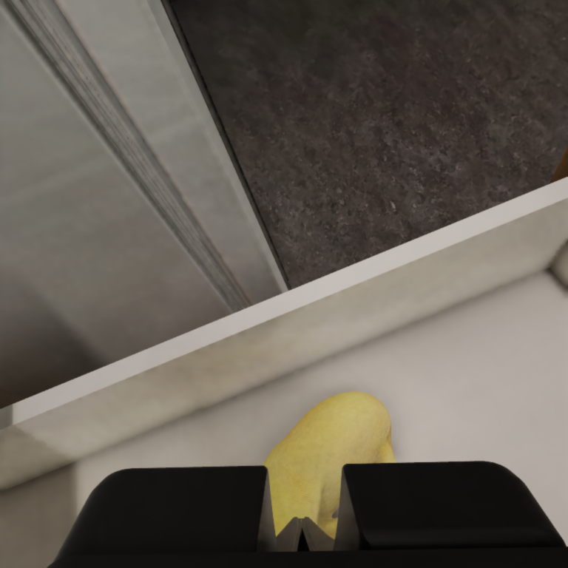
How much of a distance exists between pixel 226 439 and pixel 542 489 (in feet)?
0.670

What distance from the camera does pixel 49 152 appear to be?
9.45 inches

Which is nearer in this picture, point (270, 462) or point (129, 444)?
point (270, 462)

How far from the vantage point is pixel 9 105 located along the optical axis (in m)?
0.213

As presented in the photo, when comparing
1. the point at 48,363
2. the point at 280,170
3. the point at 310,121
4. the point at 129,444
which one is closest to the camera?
the point at 129,444

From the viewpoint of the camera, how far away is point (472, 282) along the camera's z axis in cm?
29.0

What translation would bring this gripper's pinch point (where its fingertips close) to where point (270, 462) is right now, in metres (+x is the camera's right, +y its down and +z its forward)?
(-0.014, 0.019, 0.097)

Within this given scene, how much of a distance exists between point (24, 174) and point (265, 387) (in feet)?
0.698

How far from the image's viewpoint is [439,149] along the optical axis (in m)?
1.338

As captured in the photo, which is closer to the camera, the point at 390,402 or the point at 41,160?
the point at 41,160

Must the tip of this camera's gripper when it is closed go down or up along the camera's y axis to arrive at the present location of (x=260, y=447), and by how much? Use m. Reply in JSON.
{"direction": "down", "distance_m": 0.031}

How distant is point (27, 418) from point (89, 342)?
0.569 feet

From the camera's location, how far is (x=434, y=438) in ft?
0.893

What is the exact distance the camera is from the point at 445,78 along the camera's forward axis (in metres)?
1.500

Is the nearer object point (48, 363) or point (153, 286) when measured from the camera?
point (153, 286)

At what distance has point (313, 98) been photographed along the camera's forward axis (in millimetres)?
1599

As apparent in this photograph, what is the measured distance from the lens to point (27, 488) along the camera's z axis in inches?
12.31

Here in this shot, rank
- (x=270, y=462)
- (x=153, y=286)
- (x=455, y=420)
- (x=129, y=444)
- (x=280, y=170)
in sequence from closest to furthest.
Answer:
(x=270, y=462) < (x=455, y=420) < (x=129, y=444) < (x=153, y=286) < (x=280, y=170)

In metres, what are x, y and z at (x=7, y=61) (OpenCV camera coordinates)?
(-0.133, -0.107, 0.197)

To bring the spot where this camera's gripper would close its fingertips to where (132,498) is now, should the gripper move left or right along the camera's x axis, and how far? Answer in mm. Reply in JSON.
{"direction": "left", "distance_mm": 22}

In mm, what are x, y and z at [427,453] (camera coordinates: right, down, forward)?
(94, 111, 269)

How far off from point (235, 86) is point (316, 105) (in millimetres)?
403

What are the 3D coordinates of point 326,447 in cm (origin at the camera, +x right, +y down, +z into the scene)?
(2.4, 9.2, 23.3)

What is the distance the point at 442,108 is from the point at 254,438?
4.789ft

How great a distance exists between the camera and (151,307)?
0.392m

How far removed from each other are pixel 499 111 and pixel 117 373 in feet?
5.004

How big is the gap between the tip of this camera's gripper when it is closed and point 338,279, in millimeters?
134
